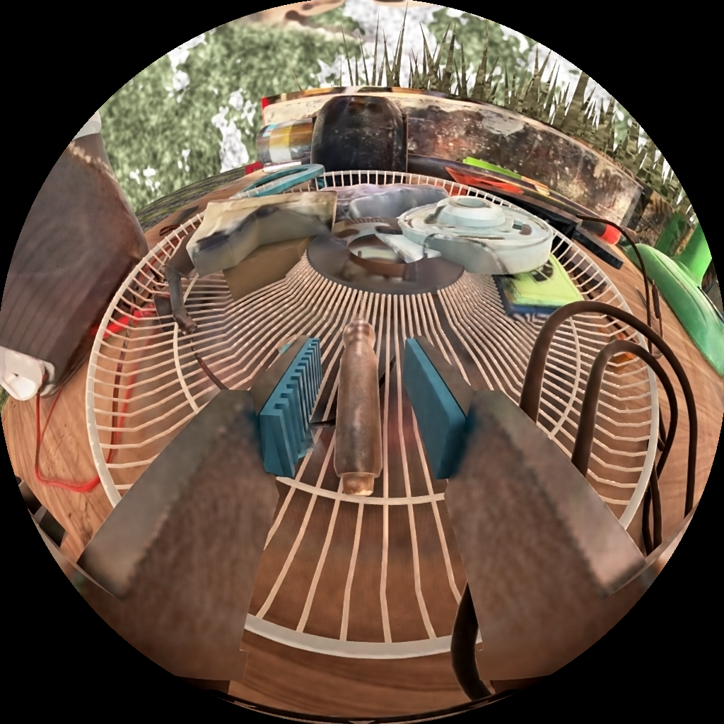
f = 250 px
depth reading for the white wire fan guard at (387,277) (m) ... 0.112
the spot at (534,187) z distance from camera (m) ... 0.284
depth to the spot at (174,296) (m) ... 0.112
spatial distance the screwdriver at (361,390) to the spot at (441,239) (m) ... 0.095
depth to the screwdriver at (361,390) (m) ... 0.082
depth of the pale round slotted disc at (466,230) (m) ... 0.128
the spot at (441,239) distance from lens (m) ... 0.120
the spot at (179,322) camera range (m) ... 0.112
